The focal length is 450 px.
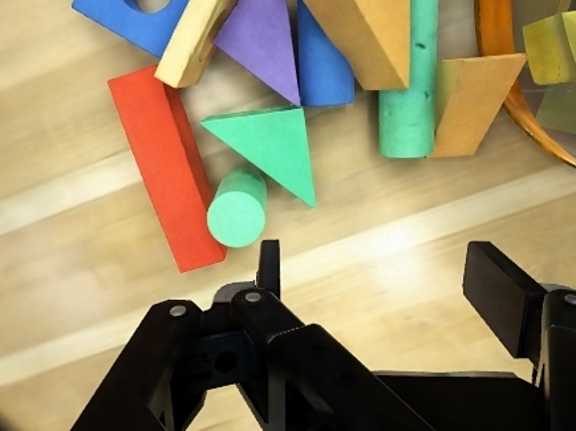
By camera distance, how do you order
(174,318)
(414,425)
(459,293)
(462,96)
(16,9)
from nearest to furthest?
(414,425) → (174,318) → (462,96) → (16,9) → (459,293)

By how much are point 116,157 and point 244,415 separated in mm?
266

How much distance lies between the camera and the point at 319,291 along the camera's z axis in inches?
15.45

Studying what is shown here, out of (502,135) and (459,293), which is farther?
(459,293)

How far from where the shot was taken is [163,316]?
0.108 metres

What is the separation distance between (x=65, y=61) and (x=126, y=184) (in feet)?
0.344

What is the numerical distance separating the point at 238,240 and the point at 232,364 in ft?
0.601

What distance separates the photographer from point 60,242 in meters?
0.372

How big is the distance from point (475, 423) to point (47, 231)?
1.217 feet

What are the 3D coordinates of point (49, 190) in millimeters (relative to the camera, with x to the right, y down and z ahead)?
(-196, -21, 357)

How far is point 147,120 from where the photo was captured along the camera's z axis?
0.303 metres

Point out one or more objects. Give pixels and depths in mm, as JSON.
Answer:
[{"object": "pale flat block", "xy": [205, 16], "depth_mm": 250}, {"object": "green cylinder block", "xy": [244, 190], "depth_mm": 292}, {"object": "red long block", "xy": [171, 131], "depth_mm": 307}, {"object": "orange triangle block", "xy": [348, 1], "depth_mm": 250}]

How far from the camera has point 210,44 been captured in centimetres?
30.6

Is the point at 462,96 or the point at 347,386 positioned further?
the point at 462,96

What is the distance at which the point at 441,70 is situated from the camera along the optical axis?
11.93 inches

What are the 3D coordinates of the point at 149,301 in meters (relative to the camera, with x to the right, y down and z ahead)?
(-0.122, 0.075, 0.392)

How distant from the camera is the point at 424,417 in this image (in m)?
0.084

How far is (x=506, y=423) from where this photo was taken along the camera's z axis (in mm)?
83
